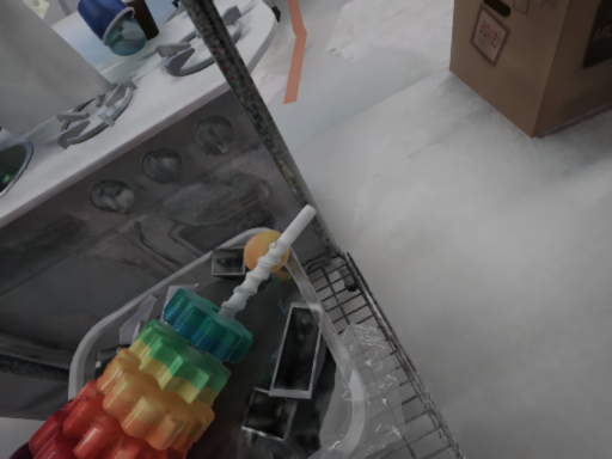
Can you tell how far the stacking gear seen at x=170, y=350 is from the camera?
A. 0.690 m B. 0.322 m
B
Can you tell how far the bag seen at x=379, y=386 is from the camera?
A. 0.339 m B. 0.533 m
A
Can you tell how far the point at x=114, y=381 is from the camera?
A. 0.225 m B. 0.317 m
B
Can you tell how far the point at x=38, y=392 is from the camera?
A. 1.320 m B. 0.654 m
B
